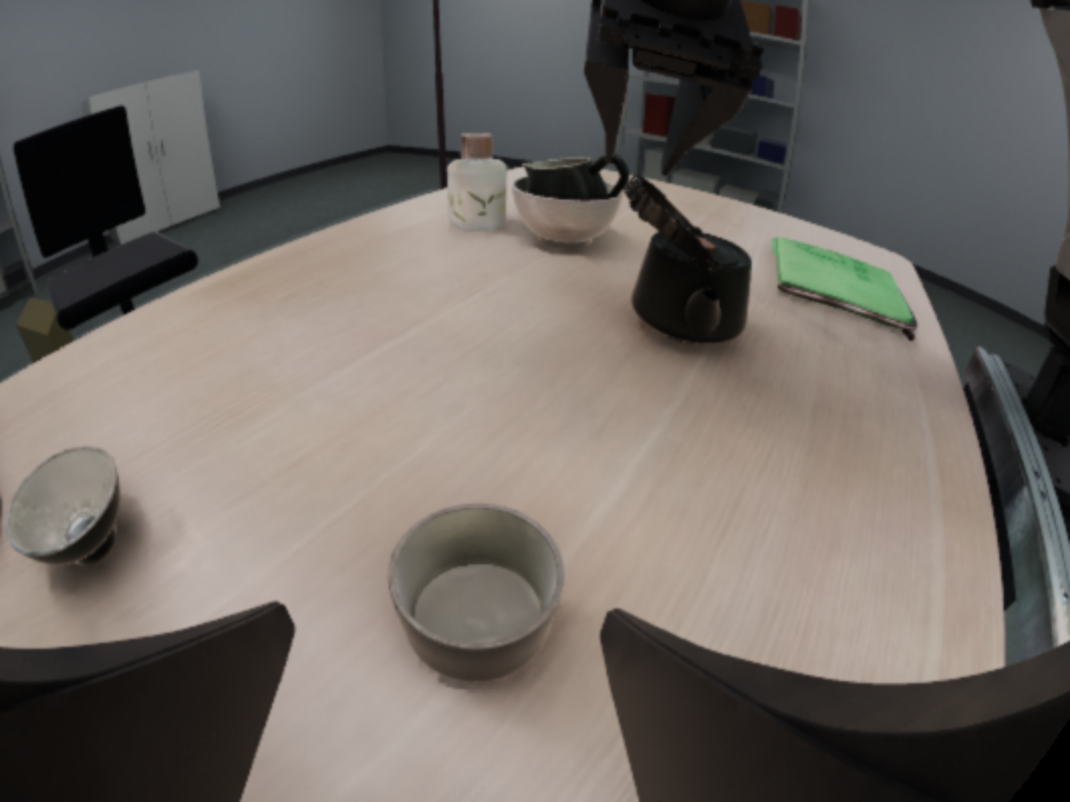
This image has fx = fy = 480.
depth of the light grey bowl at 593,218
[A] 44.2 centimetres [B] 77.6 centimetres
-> A
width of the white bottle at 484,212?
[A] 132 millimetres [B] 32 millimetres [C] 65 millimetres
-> C
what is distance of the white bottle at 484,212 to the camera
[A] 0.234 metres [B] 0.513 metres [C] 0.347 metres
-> B
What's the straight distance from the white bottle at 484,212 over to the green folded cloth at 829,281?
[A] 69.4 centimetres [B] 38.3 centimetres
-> B
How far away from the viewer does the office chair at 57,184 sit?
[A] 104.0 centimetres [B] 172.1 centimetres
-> A
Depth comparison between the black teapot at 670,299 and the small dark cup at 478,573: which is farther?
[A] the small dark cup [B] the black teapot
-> B
